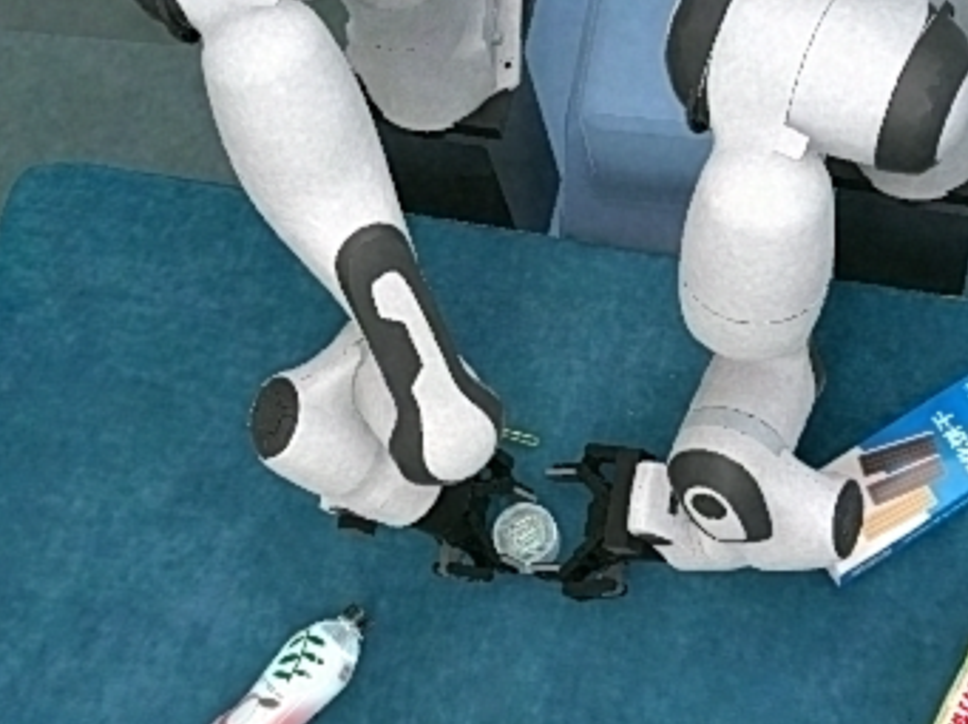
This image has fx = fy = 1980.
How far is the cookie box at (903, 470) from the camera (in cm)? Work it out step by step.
Physical size: about 10.3 cm
Edges: (878, 431), (938, 524)
Size in pixels = sqrt((938 - 878)^2 + (524 - 431)^2) = 111 px
Distance from the camera = focal length * physical size / size in pixels = 1980 * 10.3 / 111 = 183.7 cm
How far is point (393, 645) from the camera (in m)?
1.926
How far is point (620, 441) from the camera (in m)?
1.938
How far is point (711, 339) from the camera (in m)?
1.460
